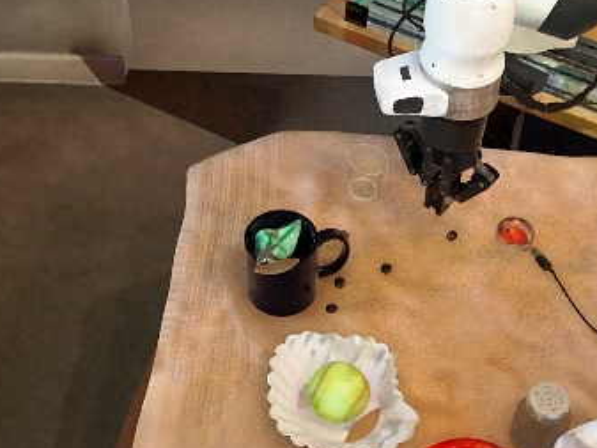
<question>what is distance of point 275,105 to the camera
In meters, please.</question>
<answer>2.62 meters</answer>
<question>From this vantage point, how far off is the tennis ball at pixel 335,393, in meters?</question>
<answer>1.11 meters</answer>
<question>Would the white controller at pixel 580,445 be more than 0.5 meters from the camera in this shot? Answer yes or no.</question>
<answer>yes</answer>
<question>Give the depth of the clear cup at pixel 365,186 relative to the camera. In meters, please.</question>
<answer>1.32 meters</answer>
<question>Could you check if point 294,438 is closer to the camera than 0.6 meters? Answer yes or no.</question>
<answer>no</answer>
